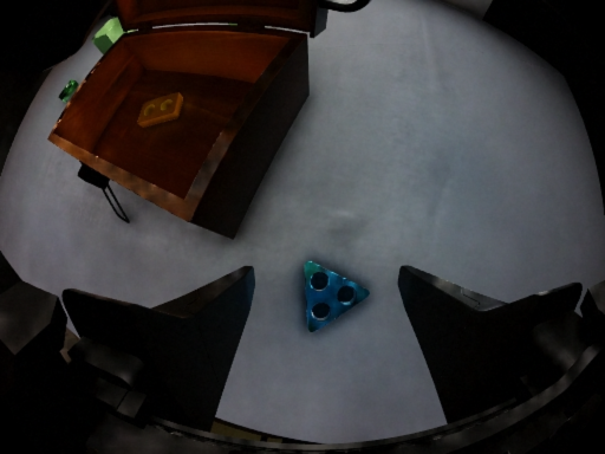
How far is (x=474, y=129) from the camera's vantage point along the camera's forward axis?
6.97 inches

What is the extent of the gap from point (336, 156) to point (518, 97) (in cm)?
27.7

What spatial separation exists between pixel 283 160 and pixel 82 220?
0.225 m

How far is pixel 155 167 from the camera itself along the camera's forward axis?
0.173m

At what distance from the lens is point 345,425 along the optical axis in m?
0.139

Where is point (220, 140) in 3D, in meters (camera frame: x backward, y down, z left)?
(-0.108, -0.043, 0.041)

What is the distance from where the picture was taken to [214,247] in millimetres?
167

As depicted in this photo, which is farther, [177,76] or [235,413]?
[177,76]

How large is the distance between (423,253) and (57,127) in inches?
13.69

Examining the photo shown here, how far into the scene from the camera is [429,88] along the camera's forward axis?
18.6cm

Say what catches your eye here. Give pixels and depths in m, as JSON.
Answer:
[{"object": "yellow block", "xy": [167, 103], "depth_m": 0.179}, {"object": "wooden box", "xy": [236, 96], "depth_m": 0.181}]

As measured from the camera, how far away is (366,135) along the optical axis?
0.178m

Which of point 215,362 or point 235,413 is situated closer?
point 215,362

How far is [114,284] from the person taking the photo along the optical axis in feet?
0.542

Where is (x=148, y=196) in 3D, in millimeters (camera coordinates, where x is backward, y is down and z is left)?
(-105, -16, 80)

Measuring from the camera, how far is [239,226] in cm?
16.6

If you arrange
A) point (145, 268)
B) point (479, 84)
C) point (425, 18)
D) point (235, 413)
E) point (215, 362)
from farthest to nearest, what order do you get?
point (425, 18) → point (479, 84) → point (145, 268) → point (235, 413) → point (215, 362)

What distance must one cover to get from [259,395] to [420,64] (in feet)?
1.124
